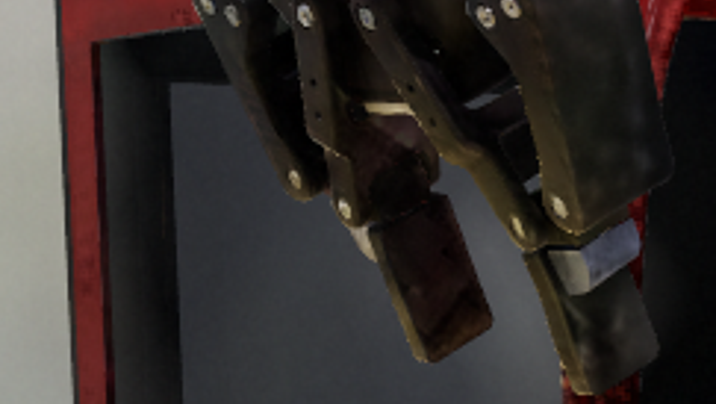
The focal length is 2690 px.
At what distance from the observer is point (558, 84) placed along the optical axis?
550 millimetres

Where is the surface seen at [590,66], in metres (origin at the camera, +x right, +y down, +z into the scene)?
(0.048, -0.028, 0.555)

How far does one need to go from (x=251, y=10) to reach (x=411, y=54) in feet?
0.228

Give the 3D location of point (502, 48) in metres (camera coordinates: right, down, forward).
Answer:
(0.030, -0.032, 0.558)

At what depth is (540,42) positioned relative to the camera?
0.547 meters

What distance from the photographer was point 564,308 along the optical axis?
594mm

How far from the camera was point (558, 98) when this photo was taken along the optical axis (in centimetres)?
55.2

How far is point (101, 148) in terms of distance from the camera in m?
0.925

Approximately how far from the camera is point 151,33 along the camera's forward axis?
88.8cm

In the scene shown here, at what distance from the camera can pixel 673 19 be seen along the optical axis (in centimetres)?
63.5

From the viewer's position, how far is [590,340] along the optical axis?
59.9 centimetres

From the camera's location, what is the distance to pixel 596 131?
560mm

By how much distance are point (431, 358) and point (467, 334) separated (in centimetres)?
1.2

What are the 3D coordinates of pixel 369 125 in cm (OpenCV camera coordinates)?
(0.3, -1.8, 63.1)
